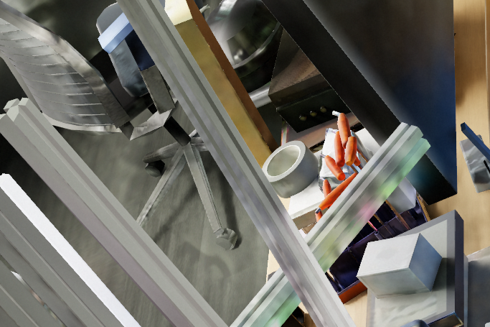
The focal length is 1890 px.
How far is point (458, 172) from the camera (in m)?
3.504
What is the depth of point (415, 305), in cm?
301.6
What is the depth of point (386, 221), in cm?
346.4
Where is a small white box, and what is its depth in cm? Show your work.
Location: (402, 258)
Edge pixels: (358, 271), (441, 260)
Span in the image = √((441 − 358)² + (271 − 260)²) = 84 px
True span ≈ 13.6 cm
Distance = focal length × true span / span in the image = 1890 × 13.6 / 84 = 306.0 cm
